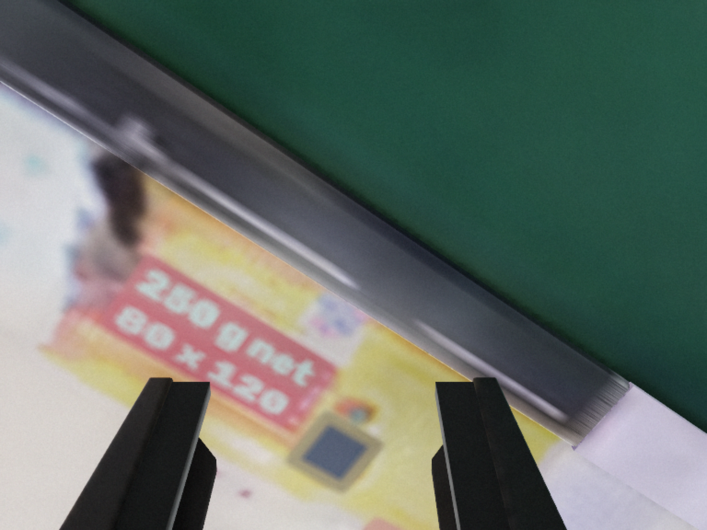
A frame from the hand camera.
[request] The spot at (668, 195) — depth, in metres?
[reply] 0.203m
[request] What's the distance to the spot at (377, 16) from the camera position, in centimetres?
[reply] 18.2cm
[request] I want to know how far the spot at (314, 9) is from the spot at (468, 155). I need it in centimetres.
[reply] 4.9cm
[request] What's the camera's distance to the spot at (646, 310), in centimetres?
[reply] 21.5cm
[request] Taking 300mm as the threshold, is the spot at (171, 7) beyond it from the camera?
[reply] No
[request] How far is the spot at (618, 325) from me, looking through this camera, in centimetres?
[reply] 21.6cm
